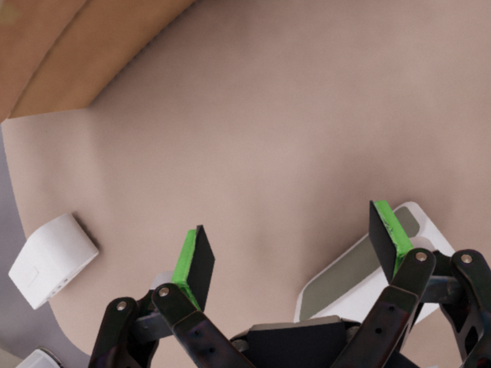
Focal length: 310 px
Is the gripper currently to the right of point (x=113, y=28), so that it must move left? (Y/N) Y
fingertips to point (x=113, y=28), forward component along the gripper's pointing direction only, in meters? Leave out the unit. 0.091
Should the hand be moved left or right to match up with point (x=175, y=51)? left
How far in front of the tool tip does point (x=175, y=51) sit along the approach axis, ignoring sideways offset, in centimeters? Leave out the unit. 14.2
